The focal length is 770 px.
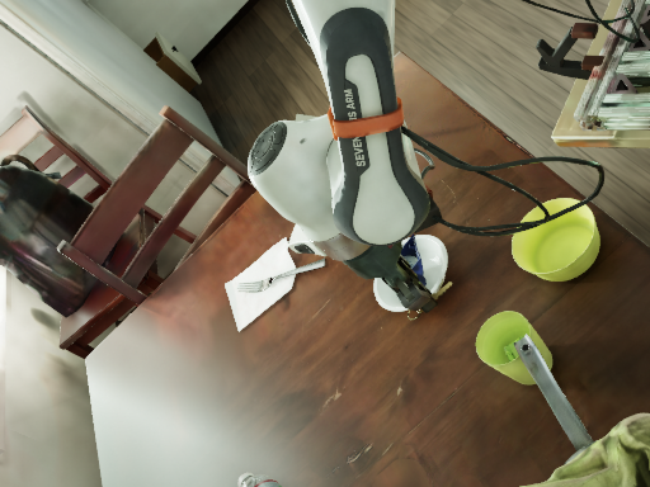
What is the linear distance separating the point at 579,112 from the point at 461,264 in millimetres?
283

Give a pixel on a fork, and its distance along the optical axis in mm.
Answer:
[312, 265], 1414 mm

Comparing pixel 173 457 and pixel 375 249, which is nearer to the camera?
pixel 375 249

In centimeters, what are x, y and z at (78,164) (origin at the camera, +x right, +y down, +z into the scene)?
(-83.6, -26.9, 260.9)

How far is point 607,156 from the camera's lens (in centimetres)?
209.3

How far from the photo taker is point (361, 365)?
121.2 centimetres

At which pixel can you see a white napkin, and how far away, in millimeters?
(272, 263), 1508 millimeters

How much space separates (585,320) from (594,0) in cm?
177.4

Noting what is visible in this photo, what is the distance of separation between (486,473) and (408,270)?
274 mm

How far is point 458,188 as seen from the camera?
1.282 meters

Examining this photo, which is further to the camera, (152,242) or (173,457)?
(152,242)

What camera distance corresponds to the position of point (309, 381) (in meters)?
1.269

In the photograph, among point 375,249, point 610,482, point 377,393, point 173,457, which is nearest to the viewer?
point 610,482

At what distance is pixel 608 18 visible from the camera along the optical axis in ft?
4.051

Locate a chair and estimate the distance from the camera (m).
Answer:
[34, 123], 2.539 m

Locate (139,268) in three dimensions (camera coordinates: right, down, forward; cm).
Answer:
(-42.8, 5.7, 177.3)

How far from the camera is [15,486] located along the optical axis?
85.17 inches

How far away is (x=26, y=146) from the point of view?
2.592m

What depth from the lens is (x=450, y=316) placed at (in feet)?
3.766

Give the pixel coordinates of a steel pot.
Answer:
(547, 388)

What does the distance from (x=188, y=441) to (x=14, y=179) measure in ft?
4.543
